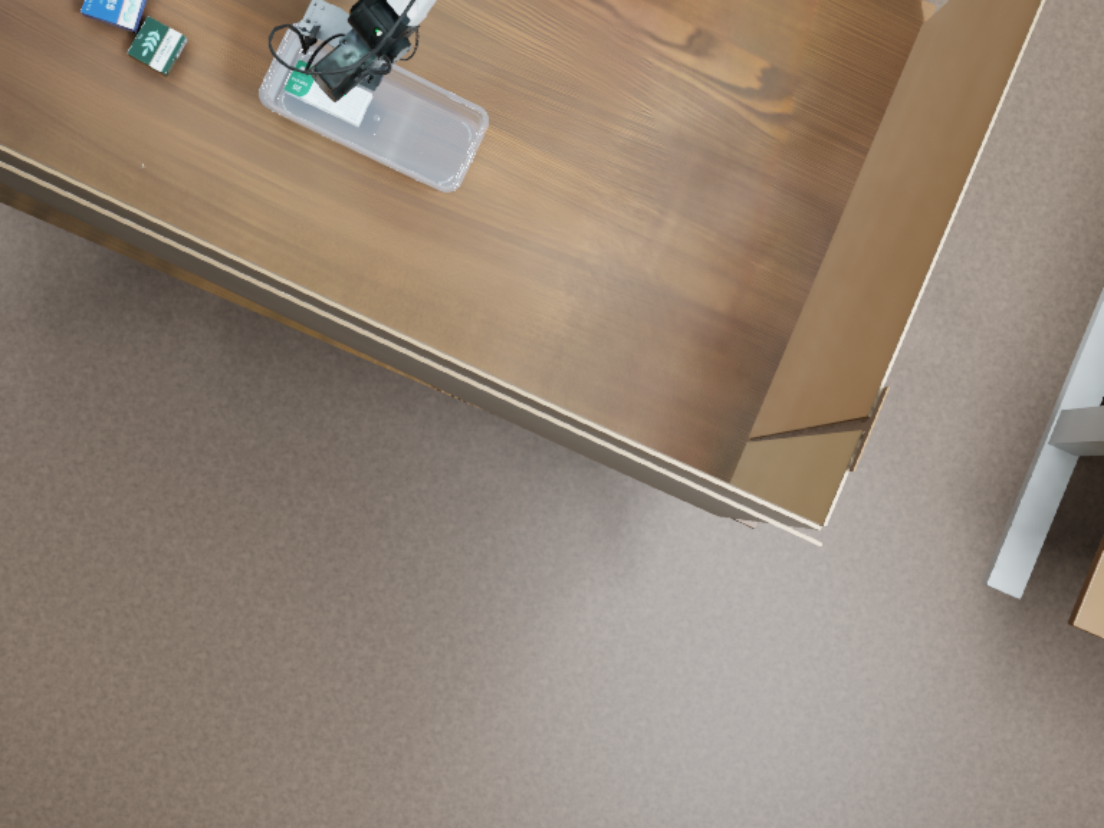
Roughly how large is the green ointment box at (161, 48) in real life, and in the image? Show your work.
Real size ≈ 6.8 cm
Edges: (136, 34), (178, 58)
Size in pixels = √((178 - 136)² + (58 - 34)²) = 48 px
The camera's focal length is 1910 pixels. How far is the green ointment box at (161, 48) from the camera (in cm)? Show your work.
Distance from the camera = focal length × real size / size in pixels = 1910 × 6.8 / 48 = 270.6 cm
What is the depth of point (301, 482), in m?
3.54
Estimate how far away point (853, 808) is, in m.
3.59
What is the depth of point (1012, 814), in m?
3.61
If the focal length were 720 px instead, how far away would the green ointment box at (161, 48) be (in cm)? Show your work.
Distance from the camera = focal length × real size / size in pixels = 720 × 6.8 / 48 = 102.0 cm
